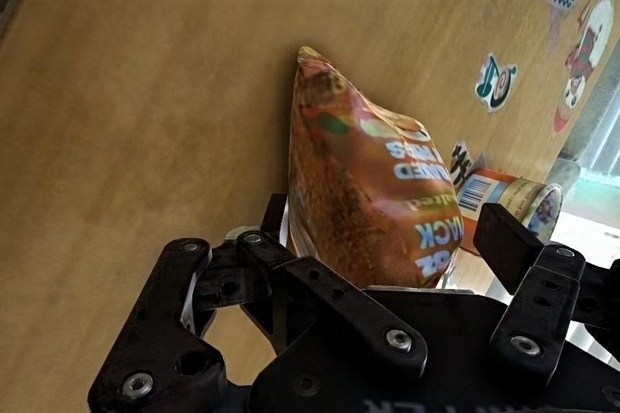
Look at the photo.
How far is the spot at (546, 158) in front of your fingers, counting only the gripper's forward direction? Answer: Estimated 26.2 centimetres.
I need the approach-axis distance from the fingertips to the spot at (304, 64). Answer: 0.5 centimetres or so.
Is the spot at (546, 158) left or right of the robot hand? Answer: Right, judging by the image.
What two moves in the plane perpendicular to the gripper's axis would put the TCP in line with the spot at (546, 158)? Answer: Move the gripper 24.4 centimetres to the right and 6.0 centimetres down.
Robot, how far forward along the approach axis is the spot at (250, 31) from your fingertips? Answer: That'd be 0.5 centimetres.
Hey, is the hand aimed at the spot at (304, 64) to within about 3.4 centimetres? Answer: Nope
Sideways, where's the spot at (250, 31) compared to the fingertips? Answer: Should be 5.6 centimetres to the left.
